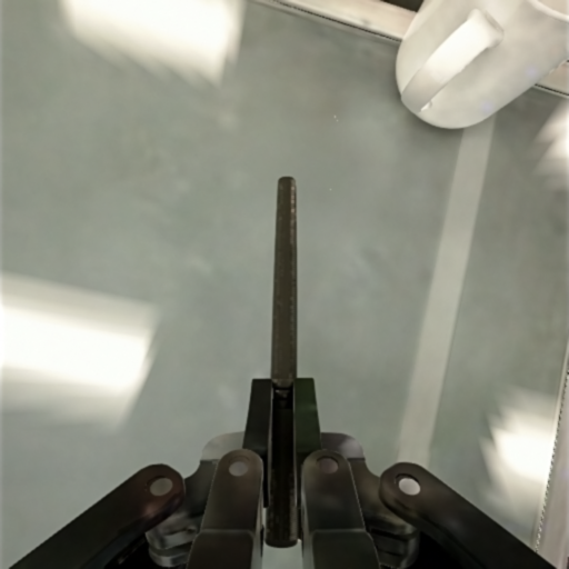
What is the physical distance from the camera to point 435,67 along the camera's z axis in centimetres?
19.4

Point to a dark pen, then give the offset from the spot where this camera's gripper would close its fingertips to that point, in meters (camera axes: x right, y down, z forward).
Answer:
(288, 321), offset (0.002, -0.029, 0.000)

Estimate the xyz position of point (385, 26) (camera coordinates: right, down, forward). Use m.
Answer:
(0.075, -0.193, 0.303)

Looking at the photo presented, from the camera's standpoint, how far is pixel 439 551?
96mm

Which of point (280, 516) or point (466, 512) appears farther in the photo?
point (280, 516)

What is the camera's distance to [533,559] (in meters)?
0.079

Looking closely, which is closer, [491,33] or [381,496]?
[381,496]

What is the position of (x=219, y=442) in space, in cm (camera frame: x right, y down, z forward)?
(-1.9, 4.5, 11.6)

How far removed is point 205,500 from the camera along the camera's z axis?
98mm

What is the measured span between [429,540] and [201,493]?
0.191 feet

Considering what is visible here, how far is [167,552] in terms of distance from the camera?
9.7 cm

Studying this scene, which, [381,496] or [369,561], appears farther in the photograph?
[381,496]

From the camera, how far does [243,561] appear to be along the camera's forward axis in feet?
0.245

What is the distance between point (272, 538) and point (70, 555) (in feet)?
0.214

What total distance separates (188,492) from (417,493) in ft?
0.179

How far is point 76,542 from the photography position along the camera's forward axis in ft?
0.269

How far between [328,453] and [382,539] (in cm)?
2.2

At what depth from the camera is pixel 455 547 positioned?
0.083 meters
